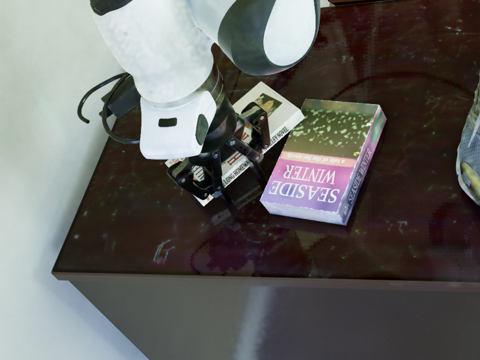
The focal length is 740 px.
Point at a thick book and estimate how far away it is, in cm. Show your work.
Location: (337, 156)
Opposite edges: (285, 144), (365, 175)
Span in pixels = sqrt((365 - 285)^2 + (175 - 144)^2) = 86 px
Real span ≈ 11.4 cm
Depth = focal length * real span / span in pixels = 740 * 11.4 / 86 = 98.1 cm
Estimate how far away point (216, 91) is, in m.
0.80
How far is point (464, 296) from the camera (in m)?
0.84
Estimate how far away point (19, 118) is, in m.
0.99
